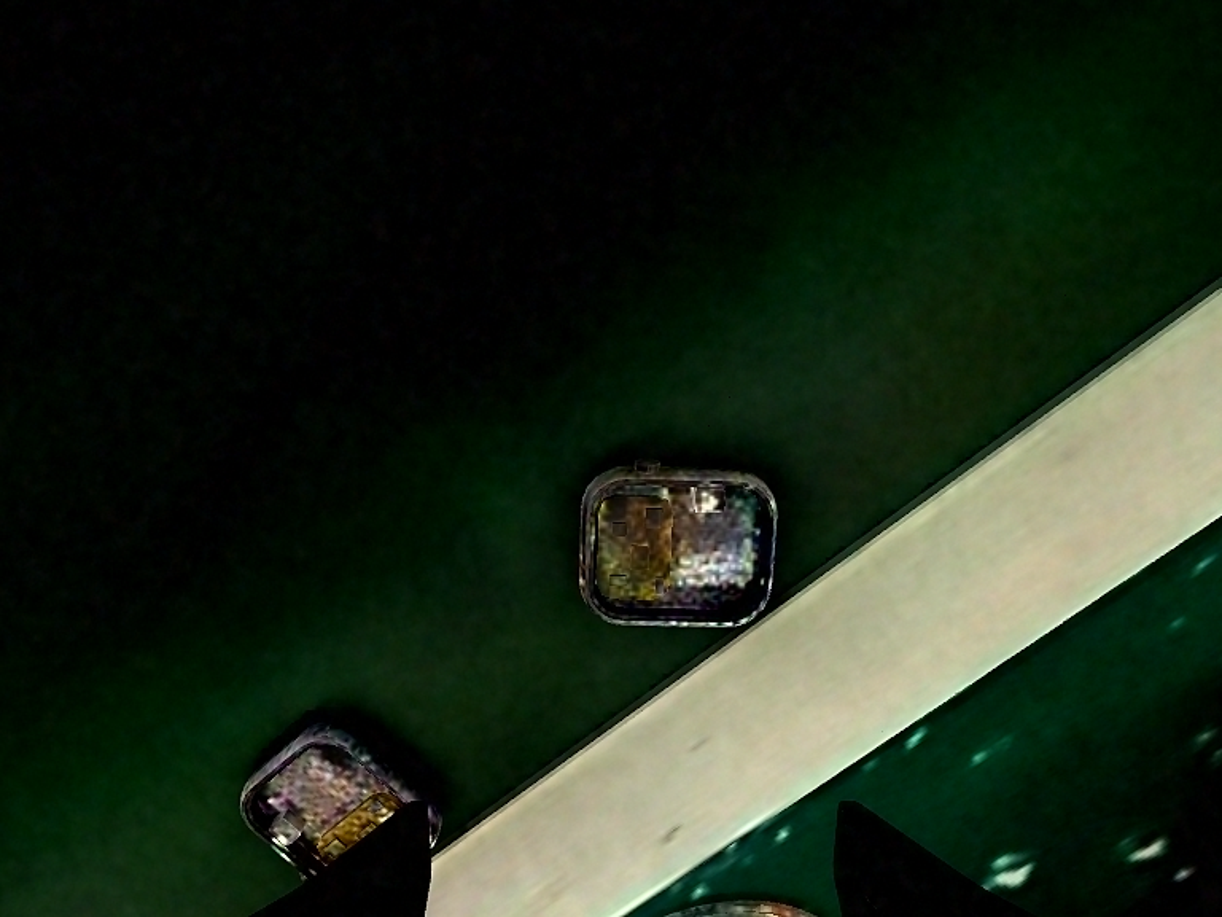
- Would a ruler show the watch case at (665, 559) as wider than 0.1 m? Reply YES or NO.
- NO
